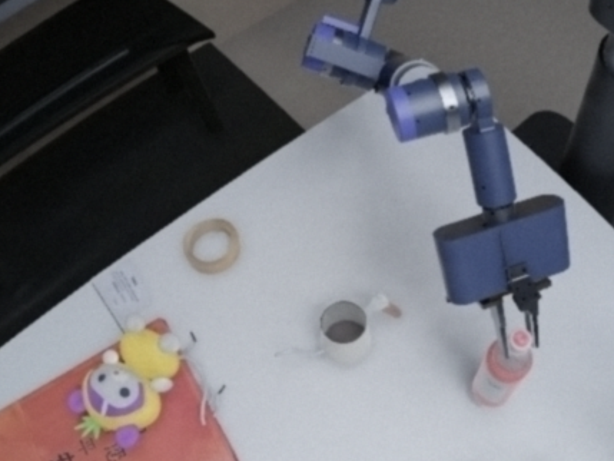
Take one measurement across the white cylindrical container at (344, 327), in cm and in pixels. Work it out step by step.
True span ≈ 9.4 cm
Edge pixels: (322, 315), (361, 358)
Span in the image = √((361 - 322)² + (358 - 315)²) = 58 px
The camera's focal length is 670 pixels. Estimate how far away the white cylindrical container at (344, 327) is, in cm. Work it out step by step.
Depth = focal length · true span / span in the image = 670 · 9.4 / 58 = 108.6 cm
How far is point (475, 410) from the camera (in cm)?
99.6
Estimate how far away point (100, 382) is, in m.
1.011
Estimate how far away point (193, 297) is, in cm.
115.7
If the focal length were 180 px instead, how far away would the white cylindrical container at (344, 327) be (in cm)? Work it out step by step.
Depth = focal length · true span / span in the image = 180 · 9.4 / 58 = 29.2 cm
